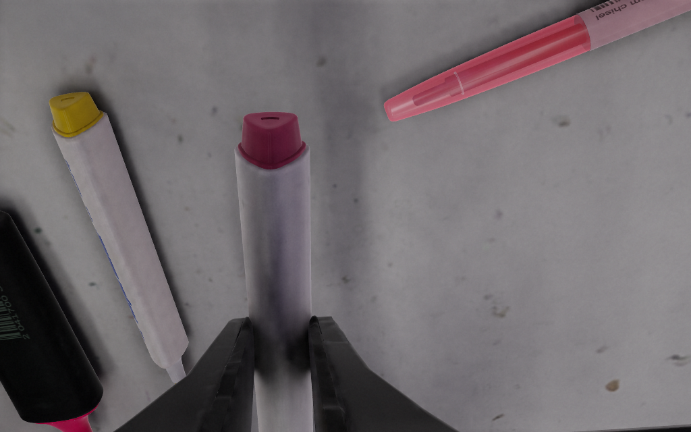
<question>How far off is the thin pink pen seen at <581, 30> from the spot at <87, 399>? Answer in cm.</question>
<answer>Somewhere around 18.4 cm.</answer>
<question>What's the distance to the white pen seen at <279, 399> from the camera position? Answer in cm.</question>
<answer>It's 14.5 cm away.</answer>
<question>depth from camera for the thin pink pen seen at <581, 30>
Answer in cm.</question>
<answer>I'd estimate 16.5 cm.</answer>
<question>how much behind the spot at <135, 124> is the spot at <679, 256>
Answer in cm.</question>
<answer>My estimate is 5.1 cm.</answer>
<question>Which is nearer to the camera, would you say: the spot at <686, 34> or the spot at <87, 399>?</question>
<answer>The spot at <686, 34> sits closer.</answer>
<question>What depth would a depth sensor at the camera report for the spot at <126, 0>? Answer in cm.</question>
<answer>15.8 cm, roughly.</answer>
<question>Estimate the camera's range to the spot at <578, 327>. Answer in cm.</question>
<answer>The spot at <578, 327> sits about 24.3 cm away.</answer>
